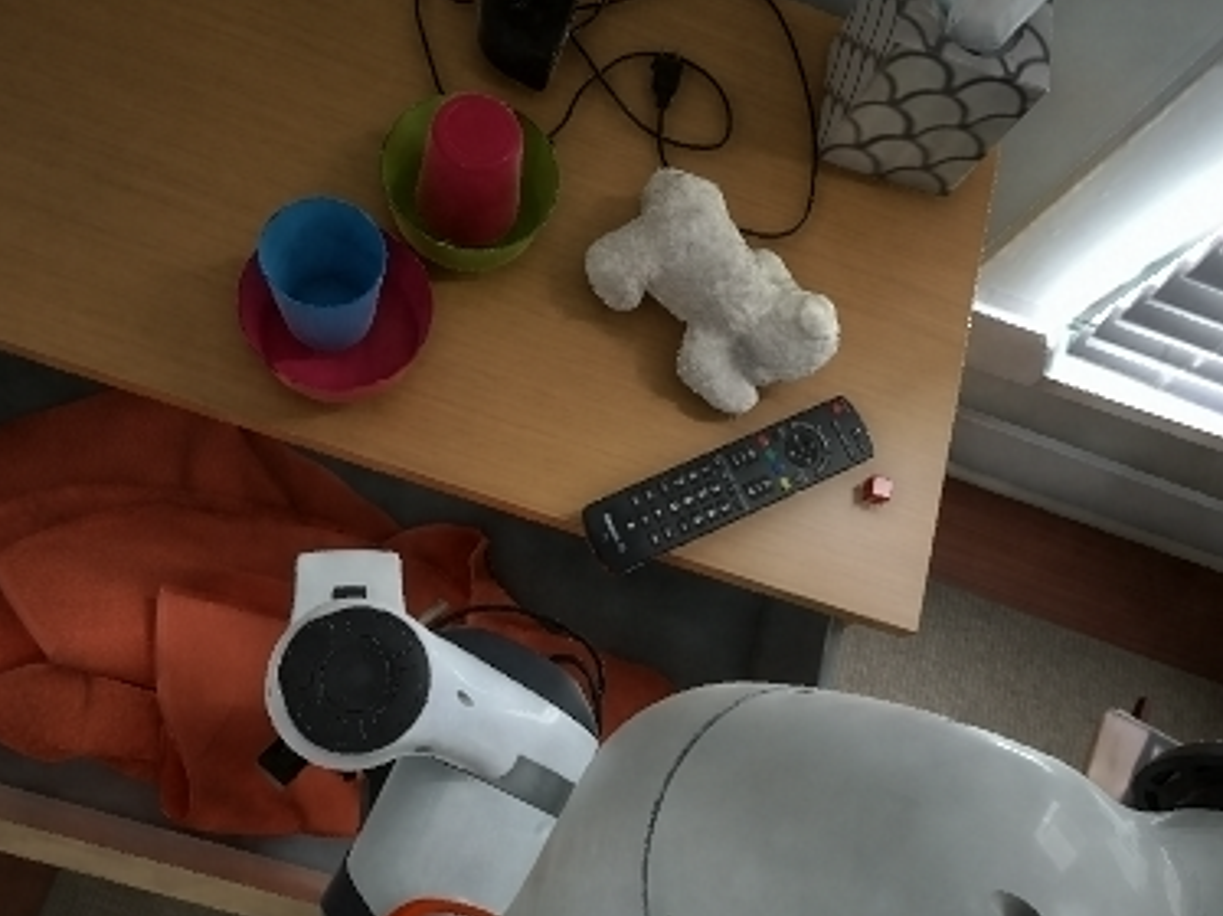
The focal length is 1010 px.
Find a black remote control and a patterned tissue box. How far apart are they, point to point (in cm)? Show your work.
Black remote control: at (730, 469), depth: about 67.6 cm
Patterned tissue box: at (982, 37), depth: about 67.1 cm
Difference in the image plane: about 33.0 cm
Depth difference = 67.6 - 67.1 = 0.5 cm
Total distance = sqrt(difference in the image plane^2 + depth difference^2) = sqrt(33.0^2 + 0.5^2) = 33.0 cm
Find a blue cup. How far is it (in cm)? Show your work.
Location: (331, 250)
Edges: (322, 197), (322, 349)
Size in the image = 349 - 197 = 152 px
Real size: about 9.2 cm
Depth = focal length * real size / size in the image = 1010 * 9.2 / 152 = 61.1 cm
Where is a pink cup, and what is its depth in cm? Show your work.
Location: (475, 204)
Edges: (465, 245), (473, 95)
Size in the image = sqrt((473 - 465)^2 + (245 - 95)^2) = 150 px
Real size: about 9.7 cm
Depth = focal length * real size / size in the image = 1010 * 9.7 / 150 = 65.3 cm
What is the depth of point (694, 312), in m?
0.681
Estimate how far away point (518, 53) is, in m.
0.716
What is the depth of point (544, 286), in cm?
71.0
